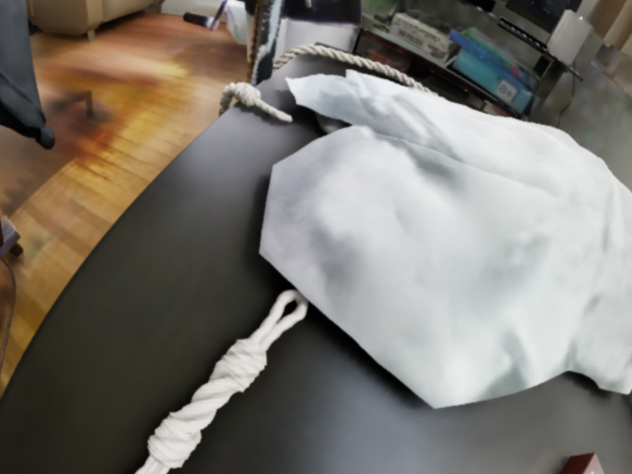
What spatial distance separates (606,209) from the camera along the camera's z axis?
126mm

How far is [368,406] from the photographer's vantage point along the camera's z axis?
116mm

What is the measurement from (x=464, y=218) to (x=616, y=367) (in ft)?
0.549

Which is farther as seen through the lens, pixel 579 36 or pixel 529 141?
pixel 579 36

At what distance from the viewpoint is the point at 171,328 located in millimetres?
117

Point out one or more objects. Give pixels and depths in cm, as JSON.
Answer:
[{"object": "white bag", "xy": [409, 196], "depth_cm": 14.0}, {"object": "clothes rack", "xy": [263, 34], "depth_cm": 20.6}, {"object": "cord", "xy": [173, 428], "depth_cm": 8.3}]

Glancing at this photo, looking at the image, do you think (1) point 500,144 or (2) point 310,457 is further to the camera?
(1) point 500,144

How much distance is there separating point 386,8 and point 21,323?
153.3 centimetres

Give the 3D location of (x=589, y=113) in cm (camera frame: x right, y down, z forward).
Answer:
(107.3, -45.2, 74.8)

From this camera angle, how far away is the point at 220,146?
18.4cm

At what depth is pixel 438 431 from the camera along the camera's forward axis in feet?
0.369

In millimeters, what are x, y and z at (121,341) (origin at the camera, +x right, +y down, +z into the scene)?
(-84, 47, 107)

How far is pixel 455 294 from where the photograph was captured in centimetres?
12.8

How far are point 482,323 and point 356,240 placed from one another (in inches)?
2.87

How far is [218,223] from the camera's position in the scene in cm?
15.2

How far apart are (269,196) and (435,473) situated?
15.7 centimetres

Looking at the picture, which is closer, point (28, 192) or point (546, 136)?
point (546, 136)

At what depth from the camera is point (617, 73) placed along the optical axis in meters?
0.525
